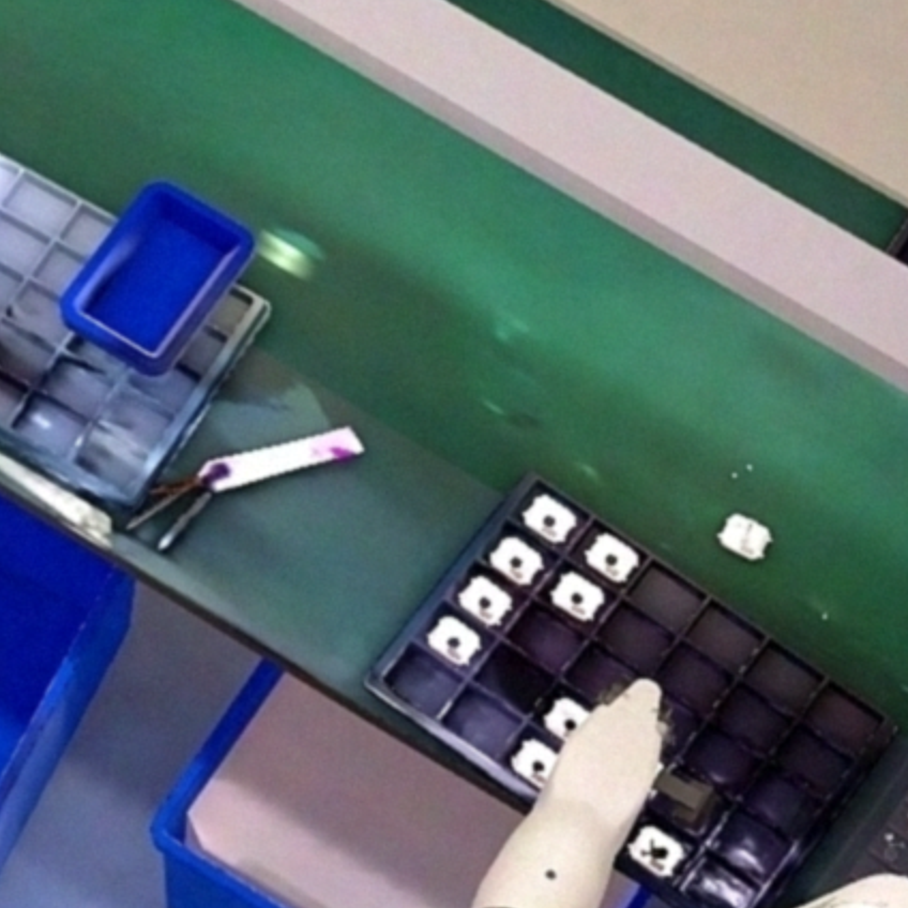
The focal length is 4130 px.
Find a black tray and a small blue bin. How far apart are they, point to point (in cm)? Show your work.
Black tray: pixel (776, 729), depth ≈ 425.9 cm
Small blue bin: pixel (125, 315), depth ≈ 441.2 cm
Difference in the image plane ≈ 80.0 cm
Depth difference = 441.2 - 425.9 = 15.3 cm
Total distance = √(difference in the image plane² + depth difference²) = √(80.0² + 15.3²) = 81.4 cm
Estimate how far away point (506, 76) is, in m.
3.03
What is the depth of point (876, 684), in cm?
430.7
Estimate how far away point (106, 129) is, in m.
4.55
